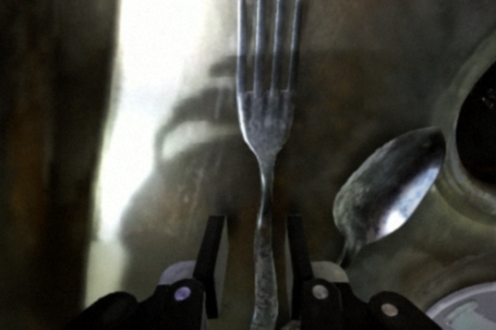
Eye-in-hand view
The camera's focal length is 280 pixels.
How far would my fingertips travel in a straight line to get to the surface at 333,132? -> 0.06 m.
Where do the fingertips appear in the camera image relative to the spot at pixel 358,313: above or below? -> Above.
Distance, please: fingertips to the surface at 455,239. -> 0.10 m.
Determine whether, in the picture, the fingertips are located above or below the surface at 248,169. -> Below.
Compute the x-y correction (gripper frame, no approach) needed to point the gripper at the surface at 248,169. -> Left: 0.00 m, up: 0.03 m.
